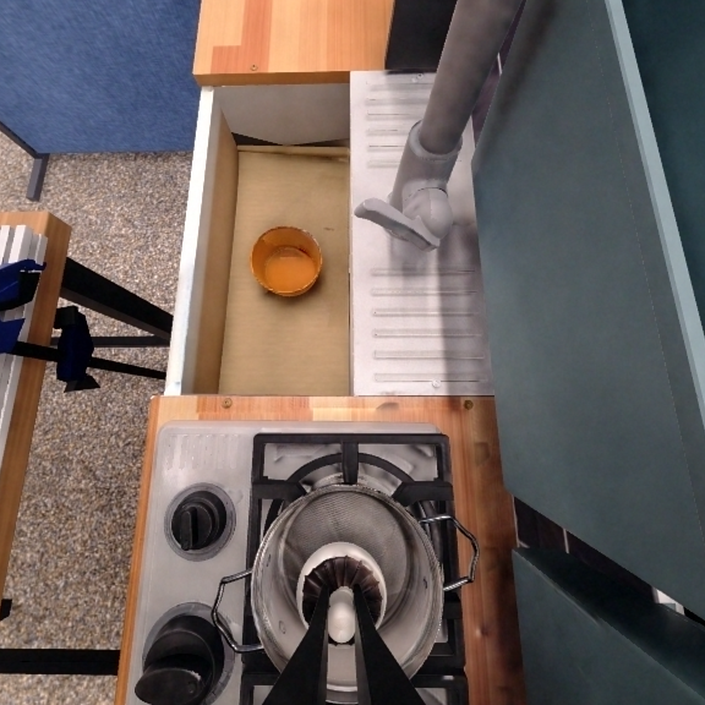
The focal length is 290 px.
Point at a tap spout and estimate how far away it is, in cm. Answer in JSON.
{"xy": [475, 64], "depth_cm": 13.5}
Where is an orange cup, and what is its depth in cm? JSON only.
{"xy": [287, 266], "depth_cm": 35.0}
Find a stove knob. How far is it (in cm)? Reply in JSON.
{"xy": [197, 526], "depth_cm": 18.8}
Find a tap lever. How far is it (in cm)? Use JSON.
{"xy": [421, 218], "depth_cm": 19.4}
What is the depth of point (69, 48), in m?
0.624
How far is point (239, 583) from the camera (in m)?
0.194
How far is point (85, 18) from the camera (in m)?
0.577
